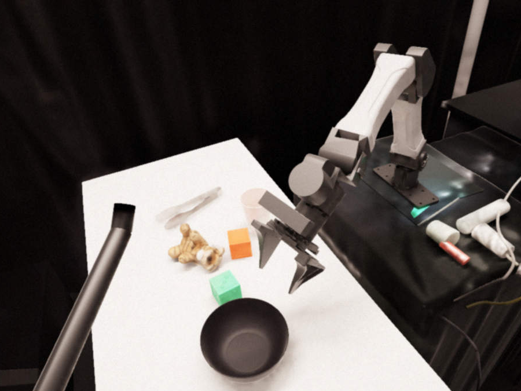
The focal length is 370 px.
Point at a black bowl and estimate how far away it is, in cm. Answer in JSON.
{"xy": [245, 344], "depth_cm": 76.7}
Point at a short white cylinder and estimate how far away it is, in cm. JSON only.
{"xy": [446, 231], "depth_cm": 83.2}
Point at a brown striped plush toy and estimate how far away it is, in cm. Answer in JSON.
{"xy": [195, 246], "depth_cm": 95.0}
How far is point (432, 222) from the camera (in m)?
0.87
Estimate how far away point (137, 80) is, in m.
1.42
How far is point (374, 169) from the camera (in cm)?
110.2
